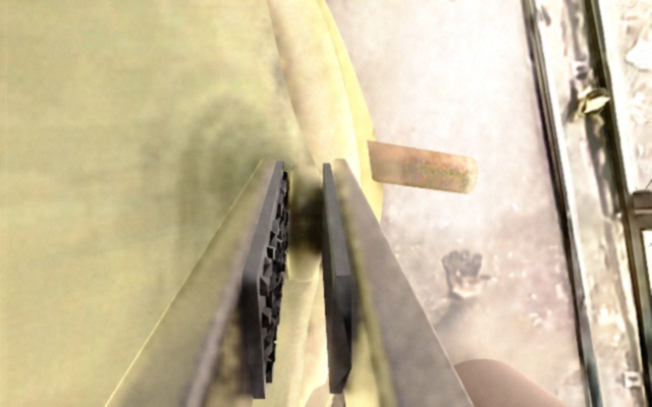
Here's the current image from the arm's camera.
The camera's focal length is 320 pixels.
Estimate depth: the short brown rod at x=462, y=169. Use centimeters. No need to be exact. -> 19 centimeters
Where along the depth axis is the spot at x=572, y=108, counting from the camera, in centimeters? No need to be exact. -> 106 centimeters
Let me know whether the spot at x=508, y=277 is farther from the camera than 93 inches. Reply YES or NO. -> NO
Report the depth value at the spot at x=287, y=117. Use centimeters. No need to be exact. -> 11 centimeters
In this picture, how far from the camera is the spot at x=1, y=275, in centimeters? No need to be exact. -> 7 centimeters
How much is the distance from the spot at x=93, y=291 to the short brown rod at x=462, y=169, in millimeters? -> 181 millimeters
